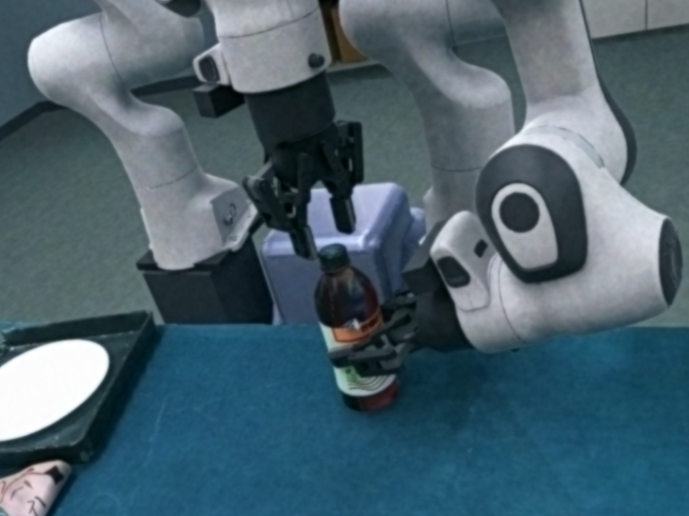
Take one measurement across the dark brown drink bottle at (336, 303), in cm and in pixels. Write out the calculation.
True span: about 6.6 cm
Endpoints: (314, 310), (376, 293)
Span in the image = sqrt((376 - 314)^2 + (310 - 293)^2) = 64 px
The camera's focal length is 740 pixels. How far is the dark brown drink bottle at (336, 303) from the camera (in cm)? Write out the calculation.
Distance = focal length * true span / span in the image = 740 * 6.6 / 64 = 76.3 cm
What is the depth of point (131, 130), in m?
1.08
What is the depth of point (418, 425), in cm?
78.0
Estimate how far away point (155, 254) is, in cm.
122.7
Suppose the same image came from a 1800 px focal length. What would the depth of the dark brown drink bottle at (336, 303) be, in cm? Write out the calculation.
Distance = focal length * true span / span in the image = 1800 * 6.6 / 64 = 185.6 cm
